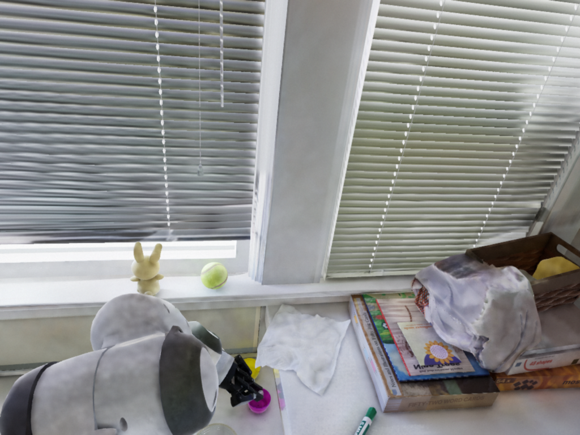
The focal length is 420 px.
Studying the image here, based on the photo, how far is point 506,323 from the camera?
2.812 ft

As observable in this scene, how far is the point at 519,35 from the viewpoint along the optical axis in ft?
2.73

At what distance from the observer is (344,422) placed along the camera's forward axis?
2.761 feet

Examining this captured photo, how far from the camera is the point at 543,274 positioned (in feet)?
3.32

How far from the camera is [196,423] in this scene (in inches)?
16.82

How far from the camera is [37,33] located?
2.269ft

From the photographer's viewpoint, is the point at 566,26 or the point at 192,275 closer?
the point at 566,26

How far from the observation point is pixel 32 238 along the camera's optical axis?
87.9 centimetres

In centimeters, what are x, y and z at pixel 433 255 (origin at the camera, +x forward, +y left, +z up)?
(111.8, -37.9, -10.1)

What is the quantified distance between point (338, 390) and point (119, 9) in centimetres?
83.4

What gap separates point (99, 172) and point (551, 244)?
3.586 feet

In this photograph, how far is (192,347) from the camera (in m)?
0.45

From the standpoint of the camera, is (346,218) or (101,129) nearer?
(101,129)

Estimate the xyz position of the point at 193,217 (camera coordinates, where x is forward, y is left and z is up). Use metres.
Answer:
(0.927, 0.212, -0.001)

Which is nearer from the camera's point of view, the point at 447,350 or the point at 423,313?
the point at 447,350

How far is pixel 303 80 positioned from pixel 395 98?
0.20 metres

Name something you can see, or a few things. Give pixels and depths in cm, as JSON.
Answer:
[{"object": "yellow toy bunny", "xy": [145, 267], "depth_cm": 92.2}, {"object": "picture book", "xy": [400, 365], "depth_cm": 90.0}, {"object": "white crumpled paper towel", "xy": [294, 339], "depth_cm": 98.8}, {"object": "white cloth", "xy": [483, 302], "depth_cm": 85.4}]

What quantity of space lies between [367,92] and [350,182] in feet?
0.66
